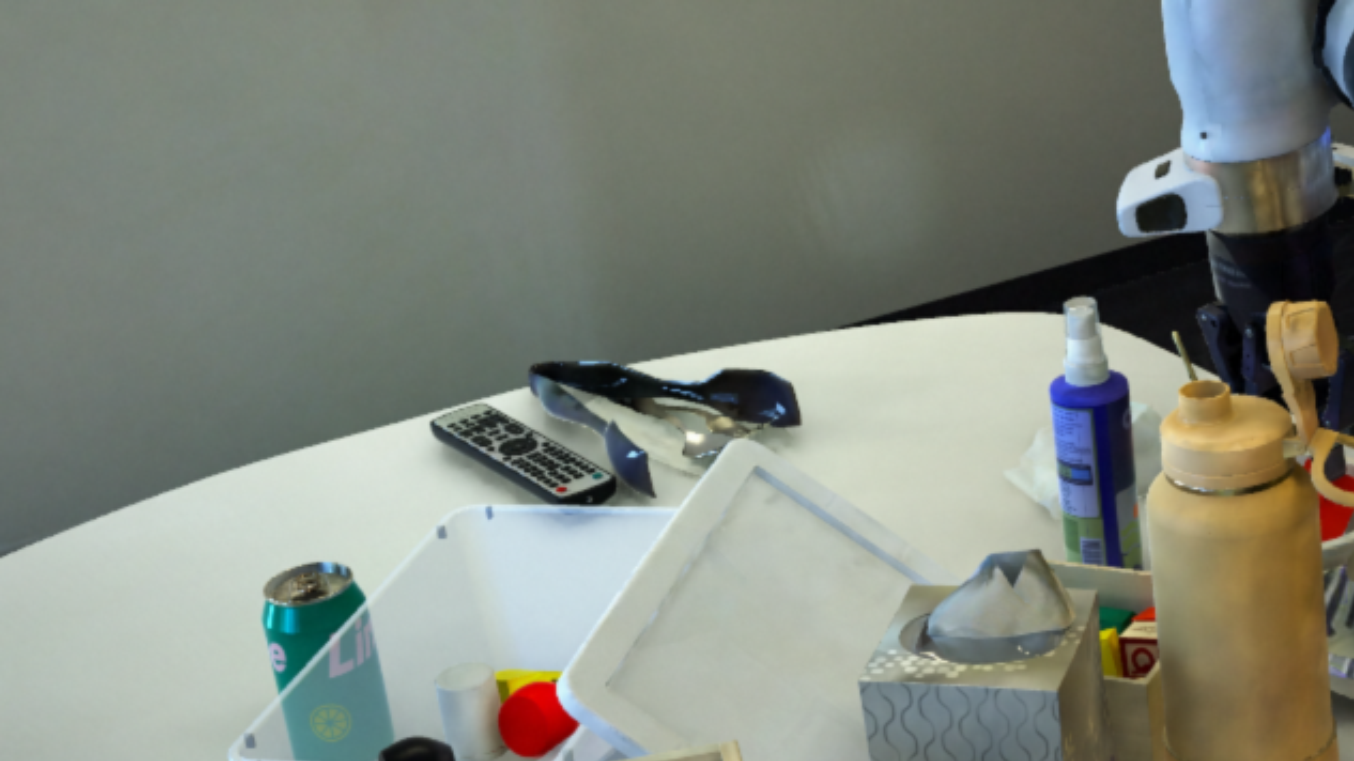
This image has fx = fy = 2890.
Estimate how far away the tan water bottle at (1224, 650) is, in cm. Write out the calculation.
True size ≈ 8.9 cm
Edge pixels: (1159, 656), (1327, 642)
Apparent size = √((1327 − 1159)² + (656 − 642)²) = 169 px
Distance = focal length × true size / apparent size = 2890 × 8.9 / 169 = 152.2 cm
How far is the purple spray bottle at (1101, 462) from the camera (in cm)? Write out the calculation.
True size ≈ 5.0 cm
Edge pixels: (1056, 467), (1135, 460)
Apparent size = √((1135 − 1056)² + (467 − 460)²) = 79 px
Distance = focal length × true size / apparent size = 2890 × 5.0 / 79 = 182.9 cm
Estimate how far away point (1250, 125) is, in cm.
167.5
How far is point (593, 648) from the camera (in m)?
1.576
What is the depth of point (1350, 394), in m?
1.735
